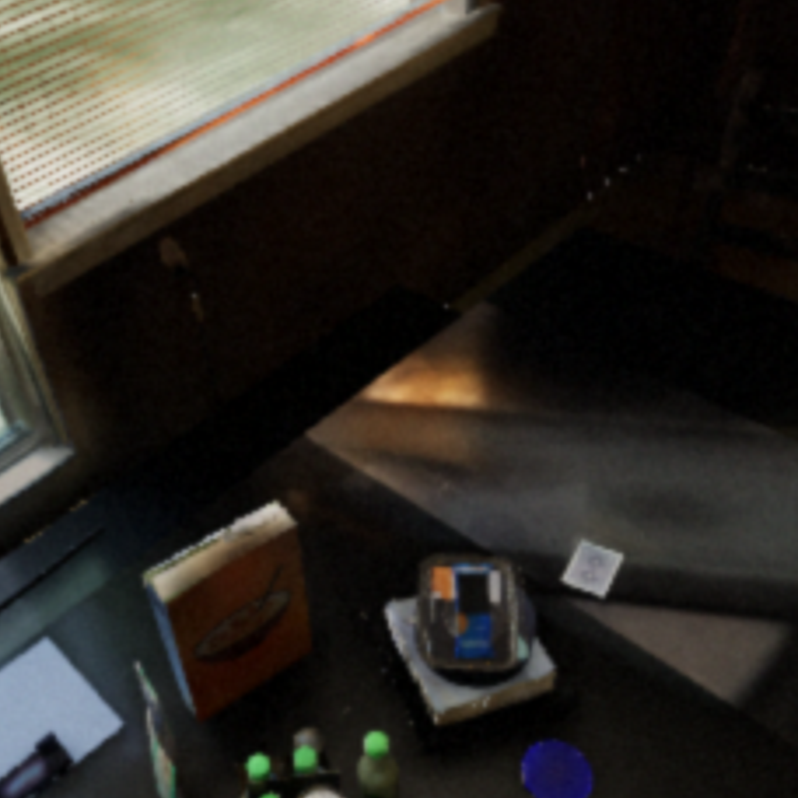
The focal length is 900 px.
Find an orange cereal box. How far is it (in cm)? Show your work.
Pixel: (246, 600)
Endpoints: (168, 650), (301, 574)
Apparent size = sqrt((301 - 168)^2 + (650 - 574)^2) = 153 px
Actual size: about 19.7 cm
Depth = focal length * actual size / apparent size = 900 * 19.7 / 153 = 115.9 cm
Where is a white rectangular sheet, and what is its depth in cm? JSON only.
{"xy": [5, 715], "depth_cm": 128.0}
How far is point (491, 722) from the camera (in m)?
1.164
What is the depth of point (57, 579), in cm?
184.1
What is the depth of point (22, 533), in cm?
198.4
